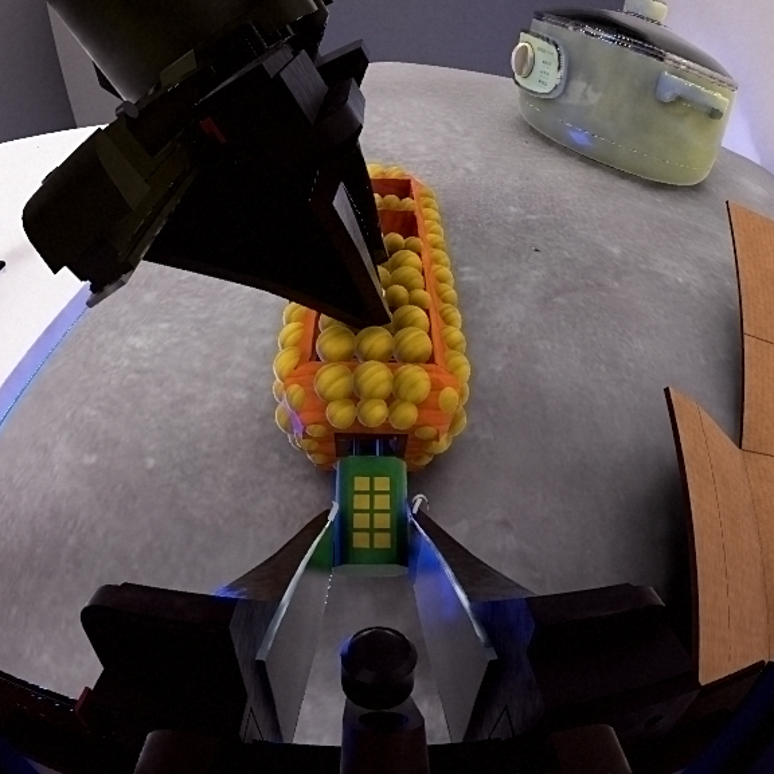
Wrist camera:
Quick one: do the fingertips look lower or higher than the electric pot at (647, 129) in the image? lower
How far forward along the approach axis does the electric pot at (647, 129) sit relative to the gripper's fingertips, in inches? 10.0in
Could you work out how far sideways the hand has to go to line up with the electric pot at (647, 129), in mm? right: 263mm
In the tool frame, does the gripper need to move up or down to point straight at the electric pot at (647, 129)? up
